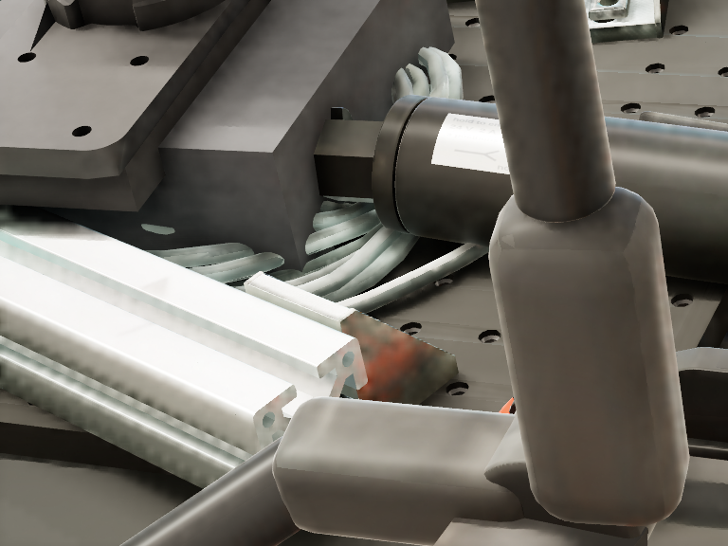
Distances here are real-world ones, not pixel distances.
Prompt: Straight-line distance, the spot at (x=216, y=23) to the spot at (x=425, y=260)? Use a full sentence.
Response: The distance separating the spot at (x=216, y=23) and the spot at (x=425, y=260) is roughly 98 mm.

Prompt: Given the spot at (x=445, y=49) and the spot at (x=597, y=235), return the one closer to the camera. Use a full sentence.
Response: Between the spot at (x=445, y=49) and the spot at (x=597, y=235), the one that comes first in depth is the spot at (x=597, y=235).

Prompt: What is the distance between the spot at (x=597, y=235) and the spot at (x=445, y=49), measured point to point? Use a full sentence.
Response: The spot at (x=597, y=235) and the spot at (x=445, y=49) sit about 490 mm from each other.

